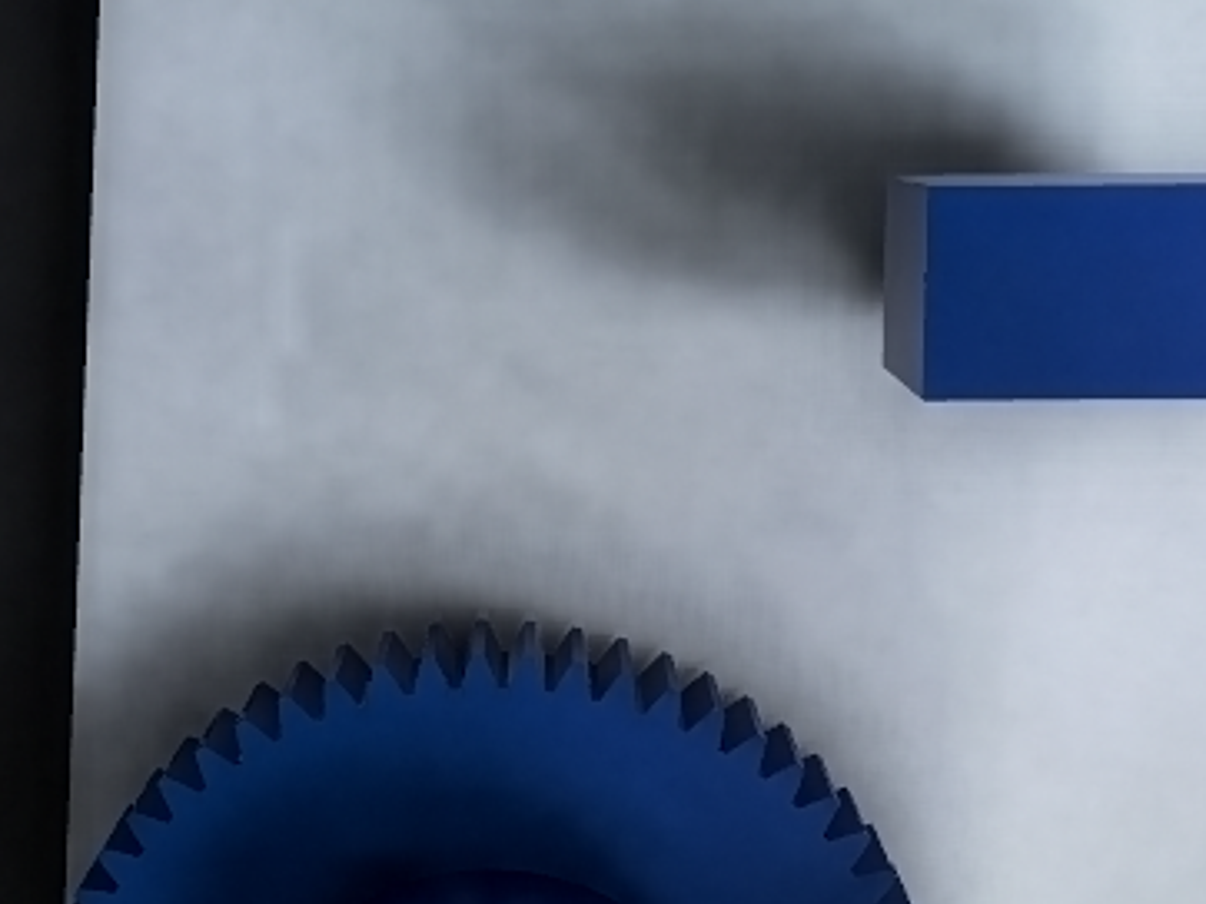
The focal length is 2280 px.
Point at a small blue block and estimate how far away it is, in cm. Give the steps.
Pixel: (1167, 307)
Edge pixels: (1094, 173), (1094, 398)
Span in the image = 398 − 173 = 225 px
True span ≈ 1.3 cm
Depth = focal length × true span / span in the image = 2280 × 1.3 / 225 = 13.2 cm
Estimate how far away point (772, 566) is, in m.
0.16
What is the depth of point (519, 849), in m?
0.15
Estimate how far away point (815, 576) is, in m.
0.16
